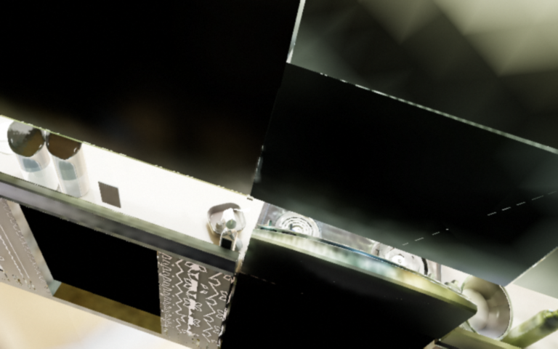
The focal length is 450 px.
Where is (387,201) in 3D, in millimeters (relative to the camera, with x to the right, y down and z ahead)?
(278, 70, 1141)

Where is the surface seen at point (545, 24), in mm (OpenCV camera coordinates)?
(441, -249, 740)

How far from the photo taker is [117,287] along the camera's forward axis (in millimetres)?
2098

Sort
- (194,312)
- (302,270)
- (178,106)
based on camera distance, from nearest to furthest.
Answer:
(178,106)
(302,270)
(194,312)

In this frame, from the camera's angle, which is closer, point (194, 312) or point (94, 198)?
point (94, 198)

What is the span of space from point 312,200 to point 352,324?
73.3 centimetres

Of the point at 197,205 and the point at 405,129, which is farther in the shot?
the point at 197,205

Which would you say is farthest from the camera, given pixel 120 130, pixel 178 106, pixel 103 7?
pixel 120 130

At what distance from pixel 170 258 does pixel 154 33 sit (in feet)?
3.192

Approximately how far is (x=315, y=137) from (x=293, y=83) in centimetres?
15.5

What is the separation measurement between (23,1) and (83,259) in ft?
4.171

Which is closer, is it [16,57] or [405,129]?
[405,129]

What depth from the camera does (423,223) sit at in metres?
1.162

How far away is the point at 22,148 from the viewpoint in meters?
1.477

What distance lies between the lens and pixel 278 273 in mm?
1556

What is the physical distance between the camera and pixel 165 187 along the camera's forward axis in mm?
1800

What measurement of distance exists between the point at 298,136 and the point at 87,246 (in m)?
1.214

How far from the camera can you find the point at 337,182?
114.2cm

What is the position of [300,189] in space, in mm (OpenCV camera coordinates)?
(58, 40, 1202)

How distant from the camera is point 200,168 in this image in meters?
1.257

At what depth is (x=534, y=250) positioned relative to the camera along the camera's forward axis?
1117 millimetres

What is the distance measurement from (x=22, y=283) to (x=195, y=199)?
4.039 feet

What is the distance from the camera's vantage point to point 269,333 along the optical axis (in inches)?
78.18
